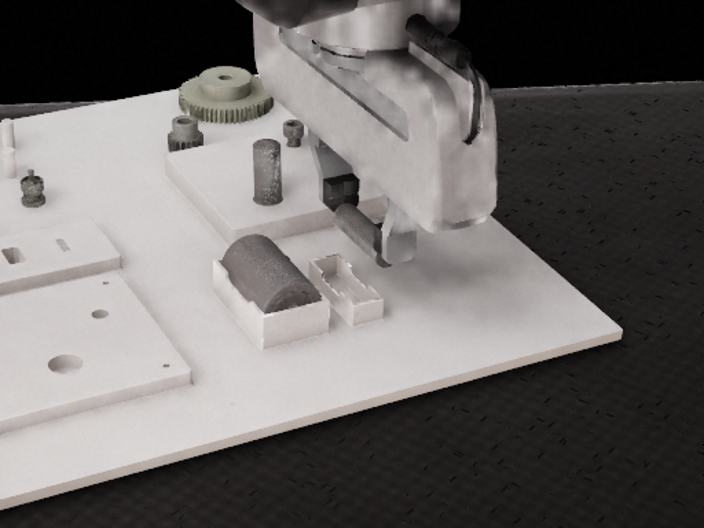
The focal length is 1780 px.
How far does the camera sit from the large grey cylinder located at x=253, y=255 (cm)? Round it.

94 cm.

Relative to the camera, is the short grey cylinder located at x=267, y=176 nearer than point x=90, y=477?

Nope.

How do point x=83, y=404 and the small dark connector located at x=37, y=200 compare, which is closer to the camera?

Point x=83, y=404.

